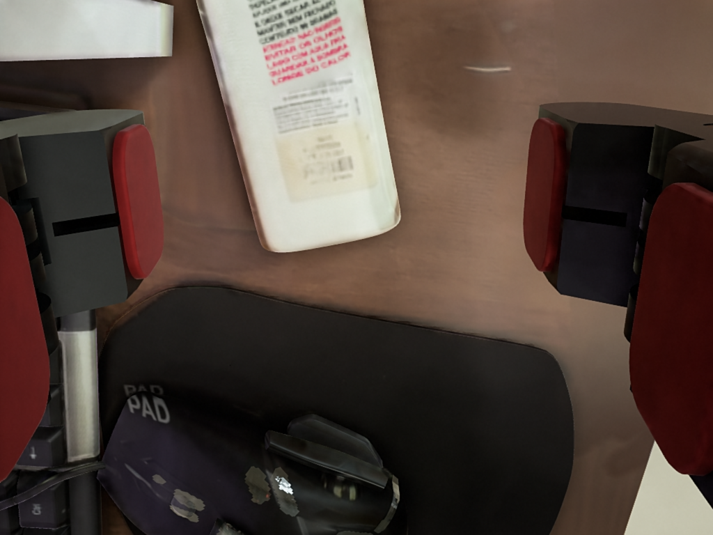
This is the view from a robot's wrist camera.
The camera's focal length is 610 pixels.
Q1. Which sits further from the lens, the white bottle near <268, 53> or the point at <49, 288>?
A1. the white bottle near <268, 53>

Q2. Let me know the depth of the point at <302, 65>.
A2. around 7.3 inches

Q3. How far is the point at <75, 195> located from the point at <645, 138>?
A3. around 4.5 inches

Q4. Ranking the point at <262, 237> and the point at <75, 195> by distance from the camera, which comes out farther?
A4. the point at <262, 237>

